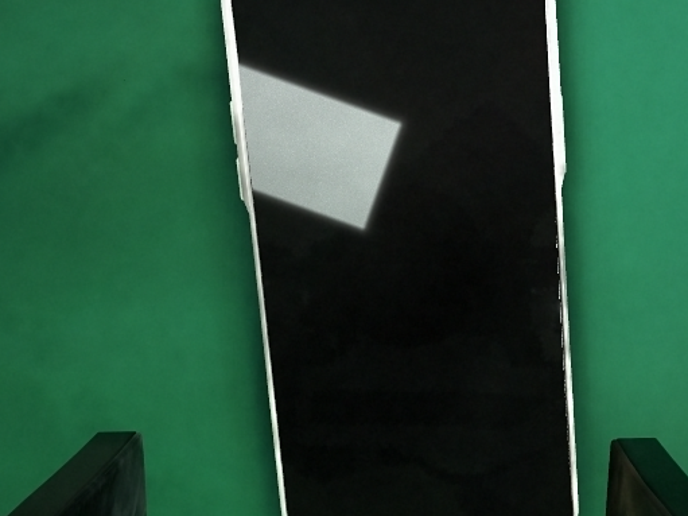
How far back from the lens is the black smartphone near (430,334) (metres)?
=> 0.194m
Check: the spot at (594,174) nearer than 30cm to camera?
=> yes
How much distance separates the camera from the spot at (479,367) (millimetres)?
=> 194mm
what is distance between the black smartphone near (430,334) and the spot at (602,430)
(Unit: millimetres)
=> 52mm
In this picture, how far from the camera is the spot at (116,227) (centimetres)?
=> 20.7cm
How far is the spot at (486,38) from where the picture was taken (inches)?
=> 7.3in
